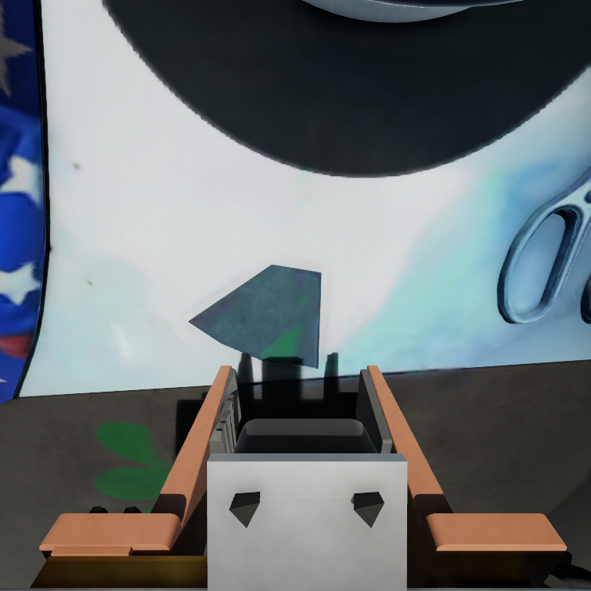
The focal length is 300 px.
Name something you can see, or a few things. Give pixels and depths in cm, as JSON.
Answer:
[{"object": "scissors", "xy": [576, 213], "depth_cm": 17.0}]

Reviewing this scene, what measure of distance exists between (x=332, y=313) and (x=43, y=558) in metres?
0.414

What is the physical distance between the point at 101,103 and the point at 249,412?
216 mm

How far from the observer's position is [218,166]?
0.166m

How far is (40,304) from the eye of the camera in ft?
0.657

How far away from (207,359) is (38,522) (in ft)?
0.880

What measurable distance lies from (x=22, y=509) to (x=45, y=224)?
0.292 metres

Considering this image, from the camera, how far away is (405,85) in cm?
15.1

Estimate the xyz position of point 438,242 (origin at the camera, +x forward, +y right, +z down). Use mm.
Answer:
(184, 87, -32)

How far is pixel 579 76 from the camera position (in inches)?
5.89

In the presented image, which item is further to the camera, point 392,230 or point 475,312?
point 475,312

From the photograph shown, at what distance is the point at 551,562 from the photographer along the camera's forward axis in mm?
66

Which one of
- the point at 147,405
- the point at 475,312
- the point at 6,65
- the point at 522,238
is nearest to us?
the point at 6,65

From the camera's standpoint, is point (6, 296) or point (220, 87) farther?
point (6, 296)

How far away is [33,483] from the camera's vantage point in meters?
0.271

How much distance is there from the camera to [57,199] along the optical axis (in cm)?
17.3

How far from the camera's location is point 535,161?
16.5 centimetres

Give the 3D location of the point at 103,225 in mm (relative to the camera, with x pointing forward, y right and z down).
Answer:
(179, -114, -42)
